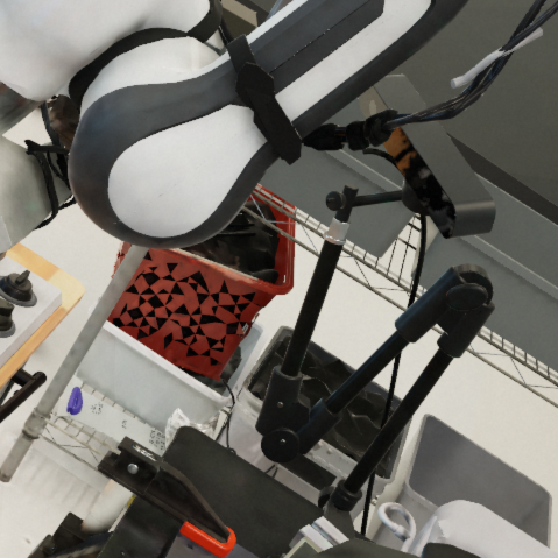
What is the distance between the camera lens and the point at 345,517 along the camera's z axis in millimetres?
1096

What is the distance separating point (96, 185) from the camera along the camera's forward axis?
745mm

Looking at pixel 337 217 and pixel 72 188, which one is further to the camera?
pixel 337 217

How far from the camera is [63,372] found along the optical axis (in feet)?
6.851

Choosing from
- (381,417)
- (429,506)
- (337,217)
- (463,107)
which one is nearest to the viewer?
(463,107)

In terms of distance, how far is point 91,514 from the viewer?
95.4 centimetres

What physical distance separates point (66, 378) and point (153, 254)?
234 millimetres

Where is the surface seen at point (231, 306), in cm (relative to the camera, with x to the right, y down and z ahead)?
(-7.7, 4.5, 219.5)

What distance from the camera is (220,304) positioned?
85.97 inches

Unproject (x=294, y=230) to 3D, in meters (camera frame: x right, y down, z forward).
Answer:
(0.026, -0.084, 2.334)

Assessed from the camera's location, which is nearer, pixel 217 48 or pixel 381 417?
pixel 217 48

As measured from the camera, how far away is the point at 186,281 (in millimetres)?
2171

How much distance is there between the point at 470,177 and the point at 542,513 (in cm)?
158.2

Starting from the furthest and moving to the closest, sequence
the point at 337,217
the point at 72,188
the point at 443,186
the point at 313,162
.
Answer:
the point at 313,162
the point at 337,217
the point at 443,186
the point at 72,188

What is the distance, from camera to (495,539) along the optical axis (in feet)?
3.367

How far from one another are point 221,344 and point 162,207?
1515 millimetres

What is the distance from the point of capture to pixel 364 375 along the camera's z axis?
3.475ft

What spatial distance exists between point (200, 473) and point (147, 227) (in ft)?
1.121

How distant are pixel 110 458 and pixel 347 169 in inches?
42.60

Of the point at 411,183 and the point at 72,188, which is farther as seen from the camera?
the point at 411,183

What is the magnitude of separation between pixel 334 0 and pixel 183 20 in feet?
0.411

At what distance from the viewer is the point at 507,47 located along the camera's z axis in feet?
2.310

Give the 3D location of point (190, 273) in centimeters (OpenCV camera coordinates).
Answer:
(-14.0, -0.9, 215.0)
